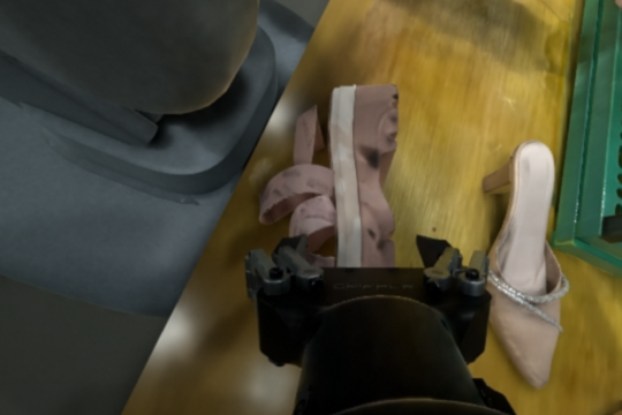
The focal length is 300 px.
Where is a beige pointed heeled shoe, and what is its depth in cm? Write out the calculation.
Pixel: (514, 273)
Opposite edges: (512, 154), (539, 388)
Size in pixels = √((539 − 512)² + (388 − 154)²) = 236 px
Actual size ≈ 25.5 cm
Depth = focal length × actual size ÷ size in pixels = 300 × 25.5 ÷ 236 = 32.4 cm
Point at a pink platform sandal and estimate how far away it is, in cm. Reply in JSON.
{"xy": [351, 194], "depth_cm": 24.0}
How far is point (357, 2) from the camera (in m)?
0.39
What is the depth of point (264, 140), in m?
0.32
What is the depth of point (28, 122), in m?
0.36
